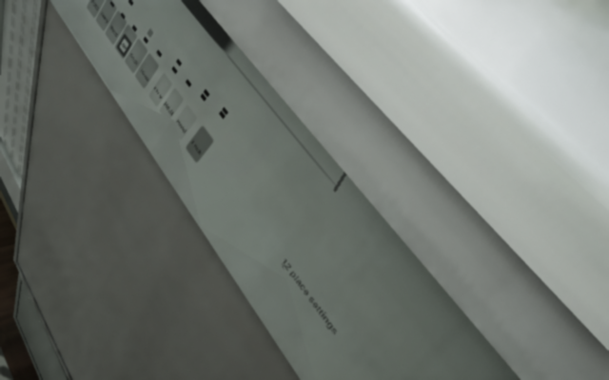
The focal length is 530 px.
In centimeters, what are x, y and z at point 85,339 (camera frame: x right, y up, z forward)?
(-25.8, -17.6, 62.8)

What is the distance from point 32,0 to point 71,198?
14.04 inches

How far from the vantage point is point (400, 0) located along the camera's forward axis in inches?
8.76

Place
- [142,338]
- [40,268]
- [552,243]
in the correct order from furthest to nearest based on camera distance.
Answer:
[40,268] → [142,338] → [552,243]

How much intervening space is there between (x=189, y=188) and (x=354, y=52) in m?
0.195

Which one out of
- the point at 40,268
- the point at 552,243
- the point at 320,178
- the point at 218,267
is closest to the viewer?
the point at 552,243

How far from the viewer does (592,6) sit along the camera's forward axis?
38.1 centimetres

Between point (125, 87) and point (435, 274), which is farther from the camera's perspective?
point (125, 87)

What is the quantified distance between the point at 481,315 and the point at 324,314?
0.112 m

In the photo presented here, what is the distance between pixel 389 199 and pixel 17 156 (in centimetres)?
89.0

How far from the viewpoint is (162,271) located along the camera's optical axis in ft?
1.471

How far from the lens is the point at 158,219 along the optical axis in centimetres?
43.5

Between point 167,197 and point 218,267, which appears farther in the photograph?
point 167,197

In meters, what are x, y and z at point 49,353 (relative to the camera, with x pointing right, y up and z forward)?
(-0.374, -0.240, 0.782)

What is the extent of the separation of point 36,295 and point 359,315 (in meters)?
0.598

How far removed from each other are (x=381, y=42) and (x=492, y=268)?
0.103 meters

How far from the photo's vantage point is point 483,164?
194mm

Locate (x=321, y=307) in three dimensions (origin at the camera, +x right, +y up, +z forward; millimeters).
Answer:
(10, -70, 319)

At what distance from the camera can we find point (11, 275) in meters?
1.020

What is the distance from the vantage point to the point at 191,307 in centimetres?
42.4

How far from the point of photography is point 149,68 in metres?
0.406

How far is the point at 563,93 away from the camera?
223 millimetres

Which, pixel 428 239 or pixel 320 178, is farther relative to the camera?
pixel 320 178
